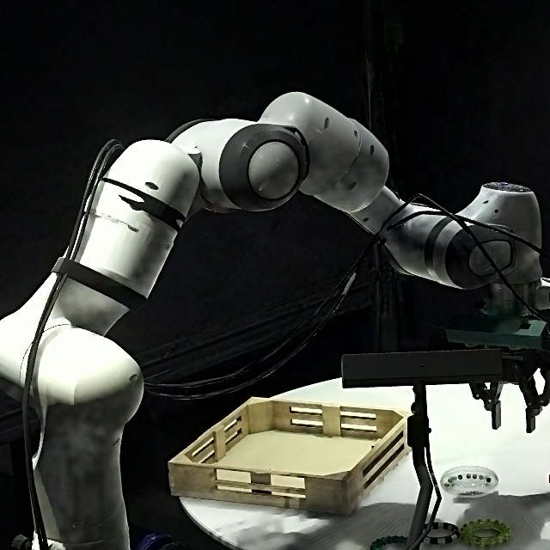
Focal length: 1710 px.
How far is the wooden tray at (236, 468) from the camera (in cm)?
256.1
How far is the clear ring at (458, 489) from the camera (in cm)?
244.7
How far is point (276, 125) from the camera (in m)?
2.05
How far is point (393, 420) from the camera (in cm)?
266.9
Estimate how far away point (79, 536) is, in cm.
201.6
